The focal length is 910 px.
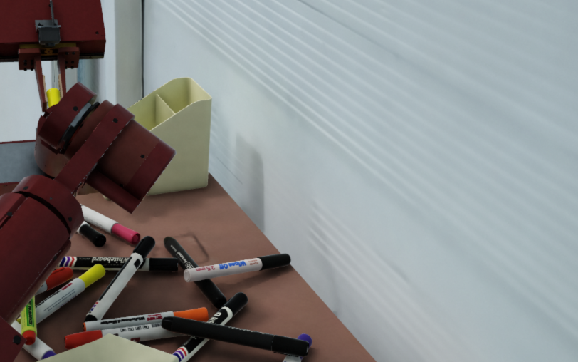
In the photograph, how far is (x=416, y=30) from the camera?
2.896 ft

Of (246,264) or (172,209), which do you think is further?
(172,209)

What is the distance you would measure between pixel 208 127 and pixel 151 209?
134 mm

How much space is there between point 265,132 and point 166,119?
0.134 meters

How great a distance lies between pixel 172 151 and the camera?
75.1cm

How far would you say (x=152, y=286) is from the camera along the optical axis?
102.5 cm

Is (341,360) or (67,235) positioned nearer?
(67,235)

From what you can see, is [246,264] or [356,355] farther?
[246,264]

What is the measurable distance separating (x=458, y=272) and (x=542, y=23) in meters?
0.263

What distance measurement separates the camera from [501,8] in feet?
2.523

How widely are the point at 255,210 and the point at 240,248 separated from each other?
7.10 inches

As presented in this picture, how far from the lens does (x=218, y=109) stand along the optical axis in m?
1.363

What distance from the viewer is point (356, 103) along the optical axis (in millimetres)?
1002

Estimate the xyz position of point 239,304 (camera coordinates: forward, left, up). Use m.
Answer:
(0.981, 0.054, -0.134)

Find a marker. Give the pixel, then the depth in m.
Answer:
(40, 311), 0.941 m

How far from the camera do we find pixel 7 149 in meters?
0.870

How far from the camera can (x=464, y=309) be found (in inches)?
34.53

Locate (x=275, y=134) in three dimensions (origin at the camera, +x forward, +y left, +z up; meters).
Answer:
(1.198, 0.018, 0.062)
